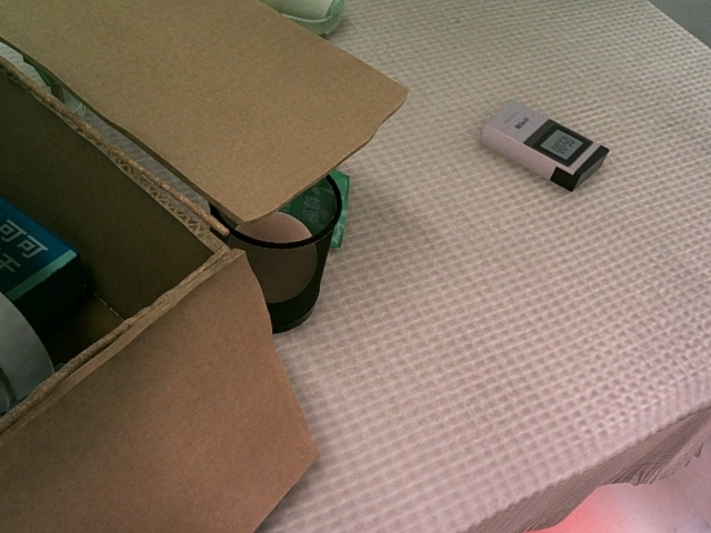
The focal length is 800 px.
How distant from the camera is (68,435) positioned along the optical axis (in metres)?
0.351

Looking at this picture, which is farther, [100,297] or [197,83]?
[100,297]

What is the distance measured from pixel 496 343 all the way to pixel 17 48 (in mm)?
380

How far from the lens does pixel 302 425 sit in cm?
47.7

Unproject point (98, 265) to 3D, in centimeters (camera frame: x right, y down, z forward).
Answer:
(-17.2, 0.0, 53.5)

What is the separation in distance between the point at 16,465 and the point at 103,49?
253 mm

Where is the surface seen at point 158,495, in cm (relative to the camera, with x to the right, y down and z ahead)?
(-9.8, 11.4, 39.9)

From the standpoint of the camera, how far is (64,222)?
0.530 metres

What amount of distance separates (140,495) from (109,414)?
5.1 centimetres

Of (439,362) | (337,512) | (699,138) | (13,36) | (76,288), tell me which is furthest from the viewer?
(699,138)

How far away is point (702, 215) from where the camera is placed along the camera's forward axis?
0.740 meters

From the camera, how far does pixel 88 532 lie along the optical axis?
0.372m

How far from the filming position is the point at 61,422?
346 millimetres

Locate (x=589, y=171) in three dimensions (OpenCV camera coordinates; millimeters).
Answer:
(213, -87, 732)

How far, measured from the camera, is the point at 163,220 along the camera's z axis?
0.430 m

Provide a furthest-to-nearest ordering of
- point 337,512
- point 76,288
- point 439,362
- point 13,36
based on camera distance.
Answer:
point 439,362 > point 76,288 > point 337,512 > point 13,36

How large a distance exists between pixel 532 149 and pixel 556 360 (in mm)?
214

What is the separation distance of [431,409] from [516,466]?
6.8cm

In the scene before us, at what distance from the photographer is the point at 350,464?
52.2cm

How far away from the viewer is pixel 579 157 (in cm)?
72.9

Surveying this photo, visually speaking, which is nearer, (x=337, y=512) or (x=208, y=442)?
(x=208, y=442)

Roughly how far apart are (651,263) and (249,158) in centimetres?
40.2

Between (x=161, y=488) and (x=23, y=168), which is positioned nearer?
(x=161, y=488)
